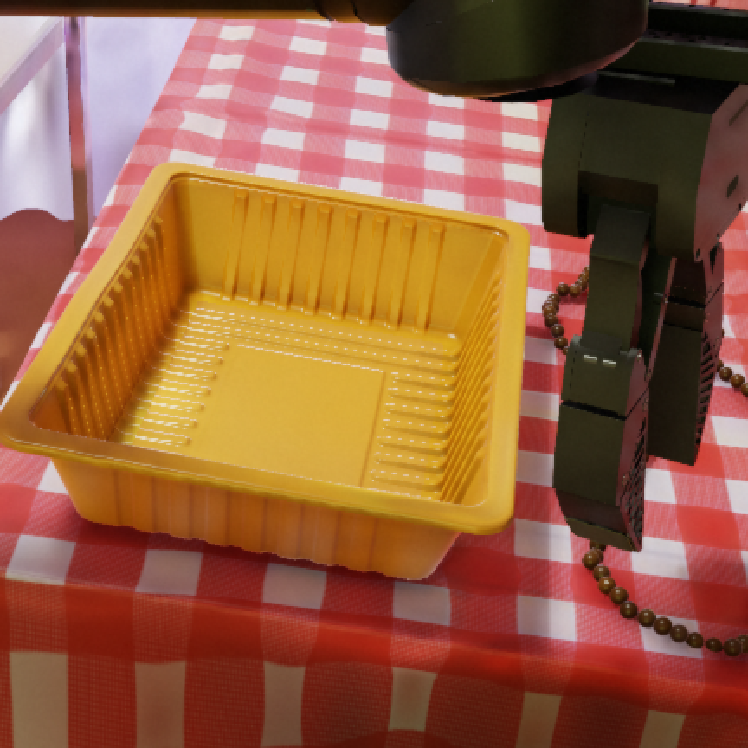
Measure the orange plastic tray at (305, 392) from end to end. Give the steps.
Real size ~ 20.5 cm
Endpoints: (53, 328), (521, 409)
Size in the image = sqrt((521 - 53)**2 + (409 - 328)**2) = 475 px
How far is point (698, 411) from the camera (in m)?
0.594
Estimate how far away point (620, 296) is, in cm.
49.8
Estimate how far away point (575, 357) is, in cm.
50.9
